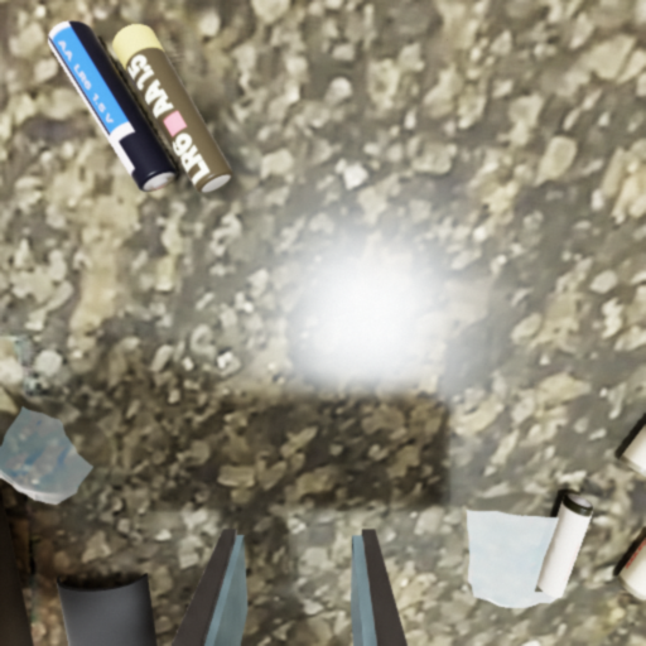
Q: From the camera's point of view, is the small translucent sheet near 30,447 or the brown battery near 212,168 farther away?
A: the small translucent sheet
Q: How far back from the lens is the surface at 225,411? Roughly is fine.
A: 0.14 metres
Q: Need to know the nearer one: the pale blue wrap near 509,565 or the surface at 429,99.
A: the surface at 429,99
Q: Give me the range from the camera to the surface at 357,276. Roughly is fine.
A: 0.13 metres
